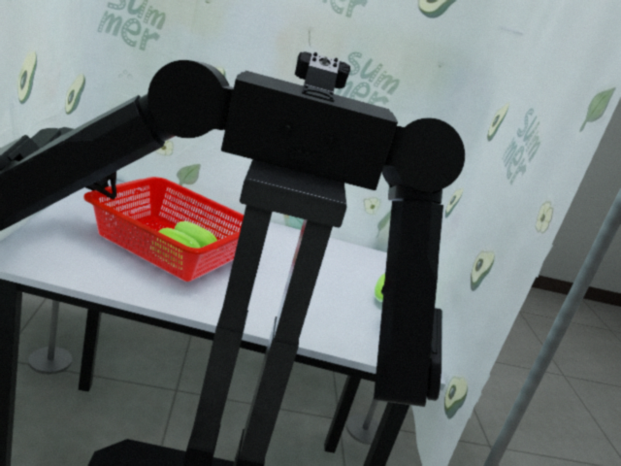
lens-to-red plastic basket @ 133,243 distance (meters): 1.32
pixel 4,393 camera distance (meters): 1.30
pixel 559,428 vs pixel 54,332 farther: pixel 559,428
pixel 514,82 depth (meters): 1.36
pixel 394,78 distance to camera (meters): 1.54
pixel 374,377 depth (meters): 1.23
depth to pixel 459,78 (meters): 1.58
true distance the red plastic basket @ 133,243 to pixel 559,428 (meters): 1.99
